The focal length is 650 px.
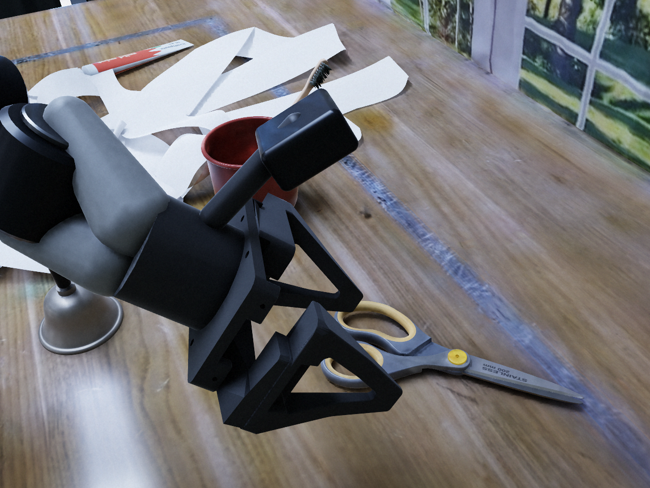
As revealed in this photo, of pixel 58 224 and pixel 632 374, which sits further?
pixel 632 374

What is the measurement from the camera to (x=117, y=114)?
841 mm

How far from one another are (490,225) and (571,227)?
0.078 metres

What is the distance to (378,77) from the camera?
886 mm

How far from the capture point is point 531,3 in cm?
76.7

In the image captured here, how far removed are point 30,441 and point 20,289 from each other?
0.595ft

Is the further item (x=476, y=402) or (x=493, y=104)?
(x=493, y=104)

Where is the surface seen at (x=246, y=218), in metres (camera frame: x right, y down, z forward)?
(-0.041, -0.013, 0.340)

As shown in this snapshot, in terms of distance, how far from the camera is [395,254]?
620 millimetres

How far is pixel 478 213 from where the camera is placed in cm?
66.1

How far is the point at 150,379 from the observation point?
1.719 ft

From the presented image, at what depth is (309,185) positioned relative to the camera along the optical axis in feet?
2.354

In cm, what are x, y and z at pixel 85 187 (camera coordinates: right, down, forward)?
(-11.0, -2.6, 30.0)

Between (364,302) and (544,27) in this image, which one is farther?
(544,27)

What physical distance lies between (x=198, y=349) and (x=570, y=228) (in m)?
0.443

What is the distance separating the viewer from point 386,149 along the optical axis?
0.764 m
